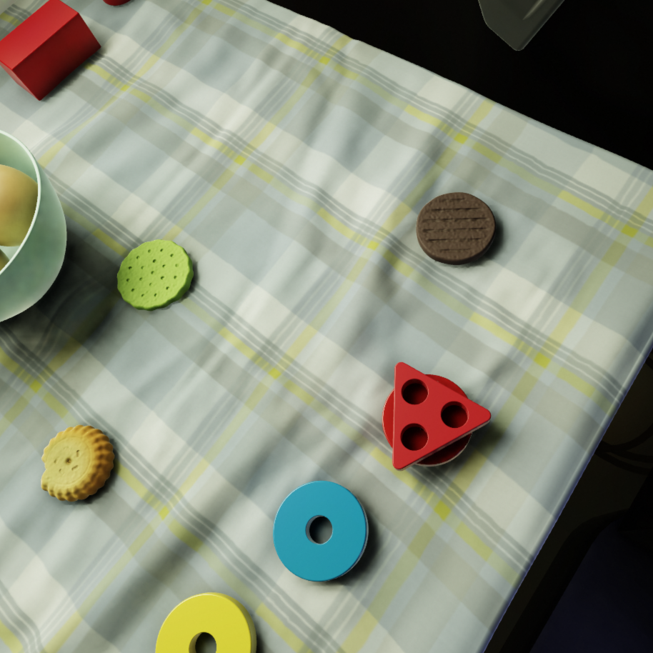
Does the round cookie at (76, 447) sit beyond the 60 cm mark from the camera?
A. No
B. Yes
A
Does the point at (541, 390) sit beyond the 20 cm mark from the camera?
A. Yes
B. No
A
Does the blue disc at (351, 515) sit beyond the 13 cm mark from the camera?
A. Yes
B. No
A
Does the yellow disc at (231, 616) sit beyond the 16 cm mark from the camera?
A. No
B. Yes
B
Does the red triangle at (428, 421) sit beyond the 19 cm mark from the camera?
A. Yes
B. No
A
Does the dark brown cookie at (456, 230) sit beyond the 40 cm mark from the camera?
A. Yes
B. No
B
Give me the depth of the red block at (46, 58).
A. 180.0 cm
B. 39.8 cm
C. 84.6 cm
B
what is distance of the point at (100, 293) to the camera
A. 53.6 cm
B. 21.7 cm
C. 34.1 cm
C
